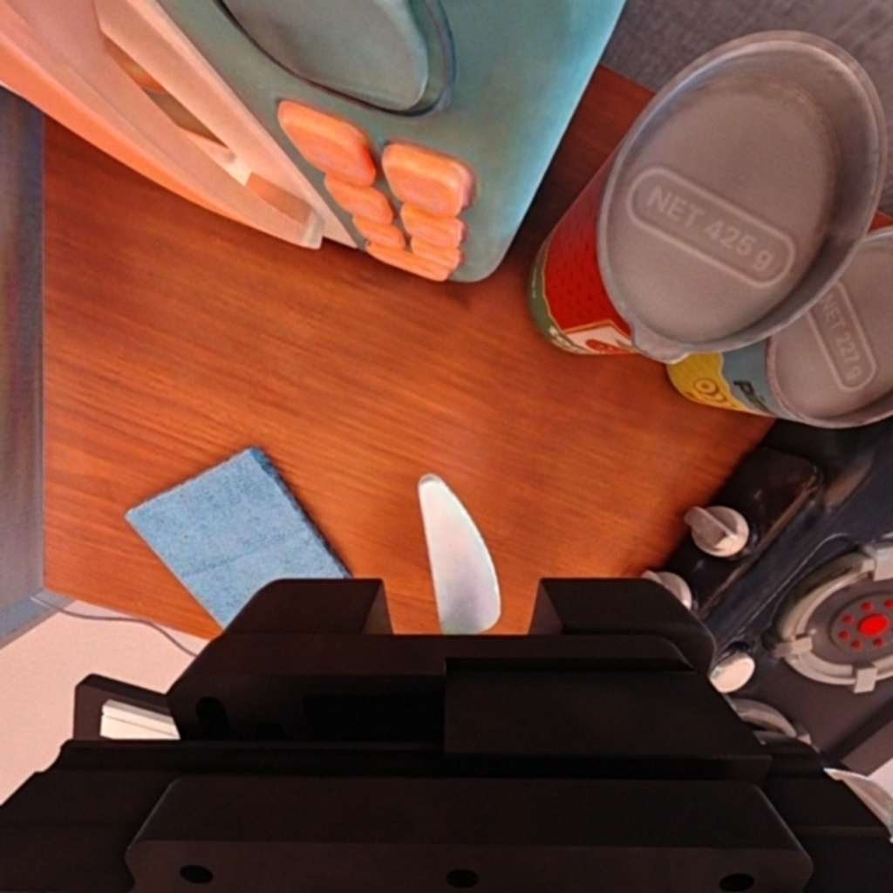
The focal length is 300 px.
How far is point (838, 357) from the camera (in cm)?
11.2
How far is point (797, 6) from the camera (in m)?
0.097
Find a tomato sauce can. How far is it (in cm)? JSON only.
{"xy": [573, 326], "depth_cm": 11.5}
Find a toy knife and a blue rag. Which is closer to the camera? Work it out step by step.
Toy knife: at (460, 561), depth ≈ 12.1 cm
Blue rag: at (242, 522), depth ≈ 18.8 cm
Compare the depths: 12.1 < 18.8
Answer: toy knife
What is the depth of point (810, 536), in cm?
14.0
